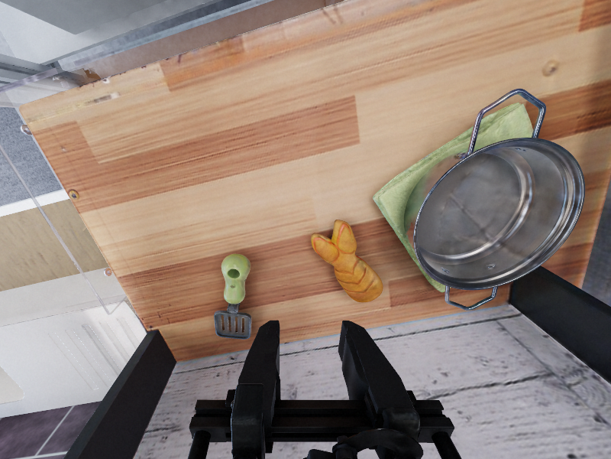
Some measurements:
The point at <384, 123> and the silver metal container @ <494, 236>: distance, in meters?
0.126 m
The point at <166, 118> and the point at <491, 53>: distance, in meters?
0.213 m
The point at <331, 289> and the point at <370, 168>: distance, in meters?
0.108 m
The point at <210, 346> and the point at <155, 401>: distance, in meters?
0.060 m
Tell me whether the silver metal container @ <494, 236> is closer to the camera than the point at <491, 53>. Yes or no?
no
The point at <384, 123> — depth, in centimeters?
17.4 cm
